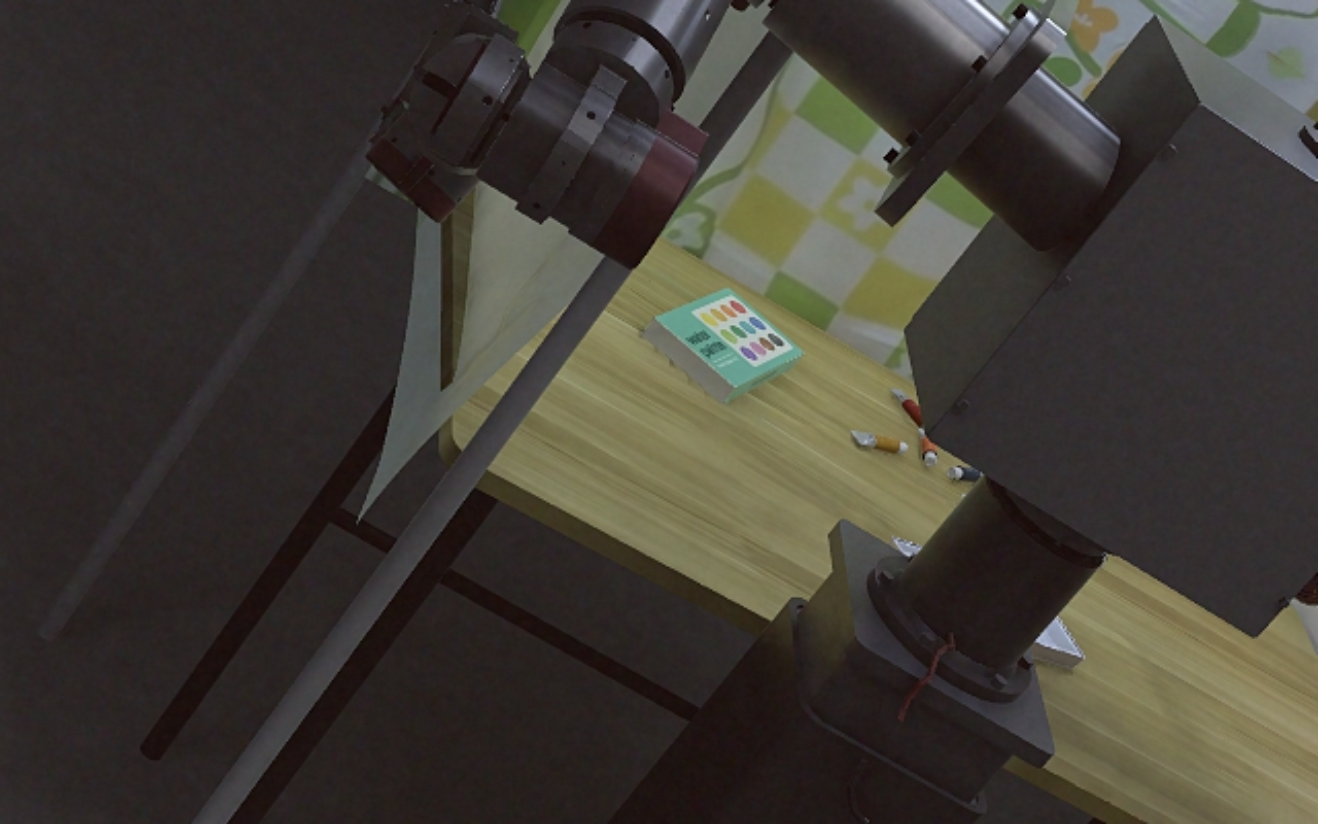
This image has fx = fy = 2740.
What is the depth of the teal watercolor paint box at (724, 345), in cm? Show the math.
Actual size ≈ 9.8 cm
Endpoints: (681, 307), (765, 381)
Apparent size = √((765 − 681)² + (381 − 307)²) = 112 px
Distance from the camera = focal length × actual size / apparent size = 2740 × 9.8 / 112 = 239.8 cm
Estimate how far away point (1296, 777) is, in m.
2.44
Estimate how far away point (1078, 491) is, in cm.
176.1
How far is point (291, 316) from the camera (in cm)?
370.1
